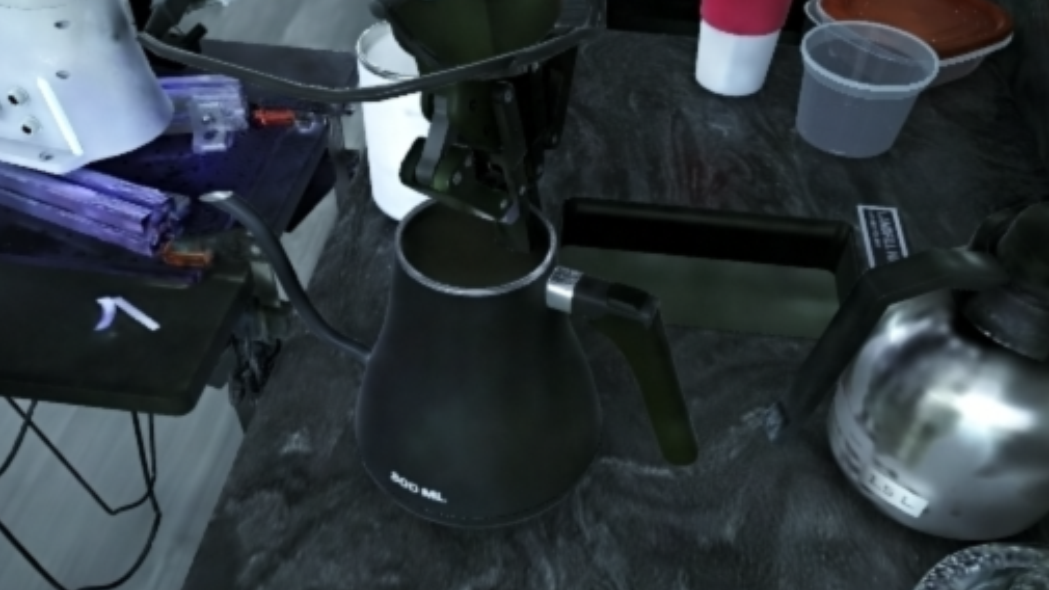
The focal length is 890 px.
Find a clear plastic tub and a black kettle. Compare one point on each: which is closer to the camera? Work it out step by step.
Clear plastic tub: at (842, 117), depth ≈ 76.6 cm
Black kettle: at (466, 358), depth ≈ 44.1 cm
Depths: 44.1 < 76.6
Answer: black kettle
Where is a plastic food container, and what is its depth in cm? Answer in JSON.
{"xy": [952, 71], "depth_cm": 86.7}
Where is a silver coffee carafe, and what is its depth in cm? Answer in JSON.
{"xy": [998, 383], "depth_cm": 45.2}
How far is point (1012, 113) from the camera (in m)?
0.86
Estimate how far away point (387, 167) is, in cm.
67.9
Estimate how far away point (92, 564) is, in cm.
147.5
